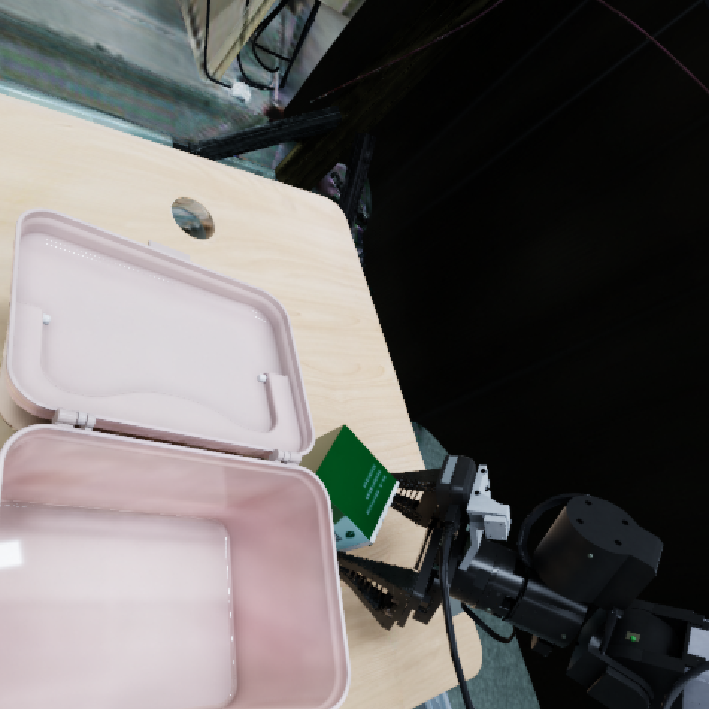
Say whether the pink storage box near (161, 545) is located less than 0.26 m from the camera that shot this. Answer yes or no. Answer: No.
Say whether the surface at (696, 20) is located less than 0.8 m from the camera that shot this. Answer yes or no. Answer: No.
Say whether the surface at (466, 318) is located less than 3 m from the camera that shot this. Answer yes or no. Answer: Yes.
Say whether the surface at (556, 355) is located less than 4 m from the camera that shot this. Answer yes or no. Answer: Yes.
